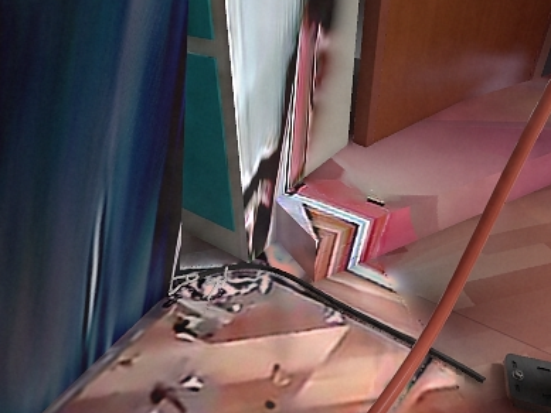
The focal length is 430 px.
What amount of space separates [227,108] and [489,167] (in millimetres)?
532

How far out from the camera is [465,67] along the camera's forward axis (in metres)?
1.05

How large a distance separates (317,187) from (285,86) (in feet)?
0.65

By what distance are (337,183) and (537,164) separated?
0.42m

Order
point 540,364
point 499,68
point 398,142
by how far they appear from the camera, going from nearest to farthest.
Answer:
point 540,364 → point 398,142 → point 499,68

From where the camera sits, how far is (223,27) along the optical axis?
1.787ft

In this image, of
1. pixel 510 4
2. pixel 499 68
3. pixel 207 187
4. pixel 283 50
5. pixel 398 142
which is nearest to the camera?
pixel 283 50

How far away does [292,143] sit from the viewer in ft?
2.46

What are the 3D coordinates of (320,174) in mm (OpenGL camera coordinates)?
(87, 60, -830)

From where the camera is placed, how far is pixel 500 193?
1.754 ft

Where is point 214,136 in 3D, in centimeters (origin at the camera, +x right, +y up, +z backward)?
(-9.0, 10.4, -64.8)

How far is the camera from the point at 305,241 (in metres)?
0.70

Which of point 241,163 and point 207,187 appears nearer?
point 241,163

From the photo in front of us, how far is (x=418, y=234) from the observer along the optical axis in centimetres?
79.3

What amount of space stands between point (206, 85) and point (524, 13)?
0.96 metres

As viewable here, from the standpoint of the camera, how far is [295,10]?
63.7cm

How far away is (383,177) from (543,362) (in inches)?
15.56

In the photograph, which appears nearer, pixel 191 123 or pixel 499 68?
pixel 191 123

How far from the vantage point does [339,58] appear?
78.3 centimetres

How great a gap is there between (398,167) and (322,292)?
1.021 ft

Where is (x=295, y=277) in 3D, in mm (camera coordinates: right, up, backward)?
(33, -120, -715)

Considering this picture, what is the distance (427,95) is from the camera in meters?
0.99

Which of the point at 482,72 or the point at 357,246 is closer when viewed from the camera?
the point at 357,246
